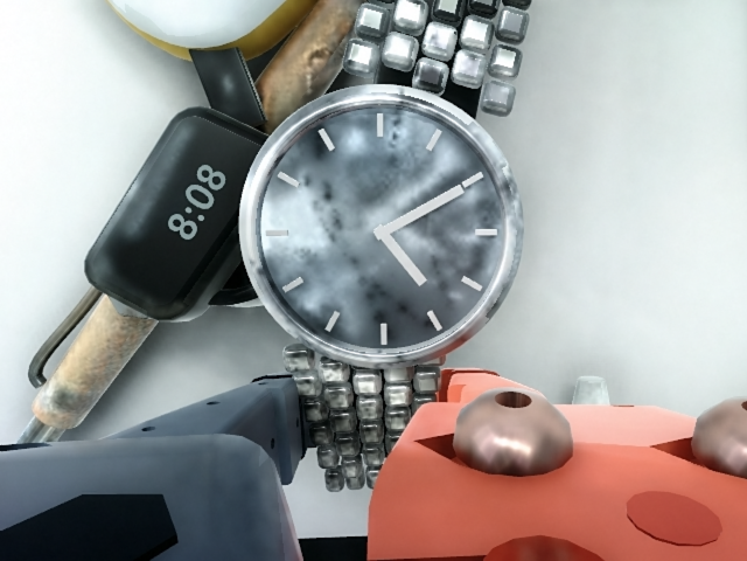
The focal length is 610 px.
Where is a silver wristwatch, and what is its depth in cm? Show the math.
Pixel: (397, 201)
Edges: (239, 239), (522, 249)
Size in pixels = √((522 − 239)² + (249 − 239)²) = 283 px
Real size ≈ 3.8 cm
Depth = focal length × real size ÷ size in pixels = 610 × 3.8 ÷ 283 = 8.2 cm
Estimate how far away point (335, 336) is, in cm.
8.6
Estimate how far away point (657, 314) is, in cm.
12.3
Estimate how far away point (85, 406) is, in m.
0.125
